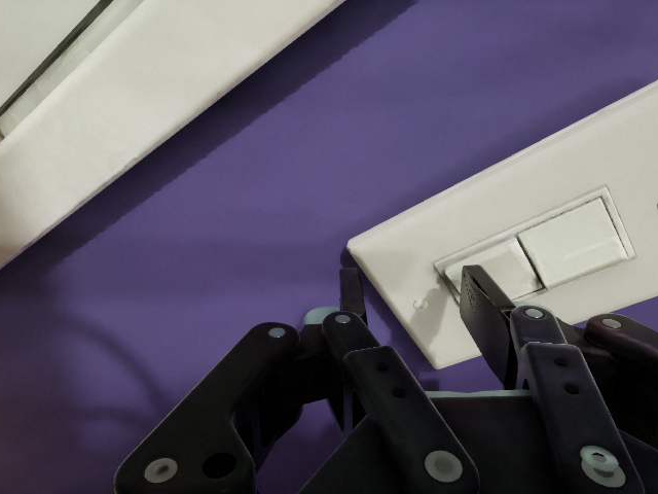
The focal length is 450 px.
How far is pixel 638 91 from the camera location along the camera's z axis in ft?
0.476

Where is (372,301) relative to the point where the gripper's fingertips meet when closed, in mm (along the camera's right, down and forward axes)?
(-10, 9, 38)

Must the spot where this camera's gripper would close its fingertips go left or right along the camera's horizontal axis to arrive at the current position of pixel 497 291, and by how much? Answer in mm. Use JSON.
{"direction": "right", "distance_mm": 23}

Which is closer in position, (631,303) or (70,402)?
(631,303)

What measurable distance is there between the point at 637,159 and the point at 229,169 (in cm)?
15.1

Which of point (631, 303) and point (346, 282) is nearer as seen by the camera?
point (346, 282)

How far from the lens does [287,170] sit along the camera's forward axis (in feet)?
0.607

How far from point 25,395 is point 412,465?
0.315 metres

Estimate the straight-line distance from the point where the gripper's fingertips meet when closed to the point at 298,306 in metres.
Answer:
0.067

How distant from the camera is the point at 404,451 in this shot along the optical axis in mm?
75

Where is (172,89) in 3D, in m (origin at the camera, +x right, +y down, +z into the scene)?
(-0.054, -0.055, 0.155)

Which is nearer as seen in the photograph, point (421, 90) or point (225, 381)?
point (225, 381)

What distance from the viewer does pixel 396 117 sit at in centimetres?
16.7

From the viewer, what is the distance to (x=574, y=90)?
0.501 ft

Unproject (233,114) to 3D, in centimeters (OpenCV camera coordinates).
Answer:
(-3.8, -5.2, 17.7)

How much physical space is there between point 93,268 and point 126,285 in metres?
0.019

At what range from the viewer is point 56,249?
8.97 inches

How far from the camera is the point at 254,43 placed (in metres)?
0.143

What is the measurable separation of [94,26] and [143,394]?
20.5 centimetres

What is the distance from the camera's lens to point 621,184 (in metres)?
0.155

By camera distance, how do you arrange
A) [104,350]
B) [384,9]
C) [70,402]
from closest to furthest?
1. [384,9]
2. [104,350]
3. [70,402]

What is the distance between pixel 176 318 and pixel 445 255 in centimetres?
14.4

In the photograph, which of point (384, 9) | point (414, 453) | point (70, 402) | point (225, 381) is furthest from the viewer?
point (70, 402)

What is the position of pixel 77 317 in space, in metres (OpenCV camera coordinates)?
(-0.140, 0.039, 0.250)

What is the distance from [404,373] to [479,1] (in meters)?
0.122

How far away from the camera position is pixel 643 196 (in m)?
0.156

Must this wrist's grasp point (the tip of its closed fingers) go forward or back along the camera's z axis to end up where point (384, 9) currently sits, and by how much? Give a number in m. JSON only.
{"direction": "back", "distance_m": 0.023}
